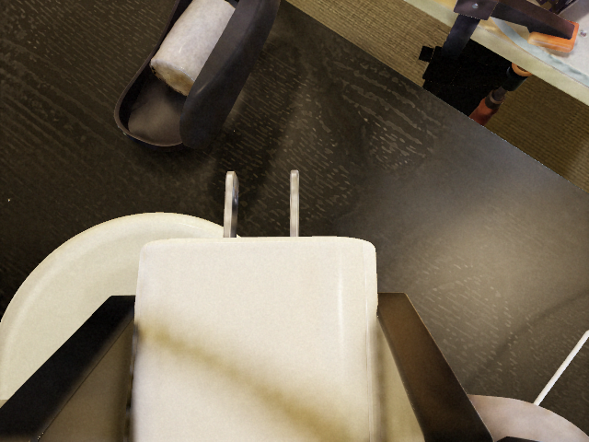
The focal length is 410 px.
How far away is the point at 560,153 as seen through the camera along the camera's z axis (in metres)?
1.123

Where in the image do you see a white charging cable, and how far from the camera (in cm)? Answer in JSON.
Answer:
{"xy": [576, 350], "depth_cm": 27.2}

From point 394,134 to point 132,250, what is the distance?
287 mm

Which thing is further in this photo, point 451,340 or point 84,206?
point 84,206

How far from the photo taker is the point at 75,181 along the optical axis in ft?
1.199

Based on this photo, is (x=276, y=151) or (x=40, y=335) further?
(x=276, y=151)

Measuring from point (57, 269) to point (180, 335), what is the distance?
9.7 centimetres

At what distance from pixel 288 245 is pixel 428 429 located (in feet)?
0.107

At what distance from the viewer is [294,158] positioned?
36.6 centimetres

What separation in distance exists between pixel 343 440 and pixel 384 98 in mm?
359

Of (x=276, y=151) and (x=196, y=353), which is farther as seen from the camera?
(x=276, y=151)

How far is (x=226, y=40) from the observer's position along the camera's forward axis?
0.933 ft

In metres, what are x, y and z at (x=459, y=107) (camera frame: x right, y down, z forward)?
(0.224, -0.154, 0.552)

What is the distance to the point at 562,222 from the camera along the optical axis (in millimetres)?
350

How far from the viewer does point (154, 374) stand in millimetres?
61

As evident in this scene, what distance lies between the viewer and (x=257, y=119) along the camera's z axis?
37.5cm

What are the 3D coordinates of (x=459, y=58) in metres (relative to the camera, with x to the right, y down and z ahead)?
(0.165, -0.162, 0.407)

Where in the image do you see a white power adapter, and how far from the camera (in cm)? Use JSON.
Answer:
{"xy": [302, 331], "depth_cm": 6.1}

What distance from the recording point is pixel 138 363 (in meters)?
0.063
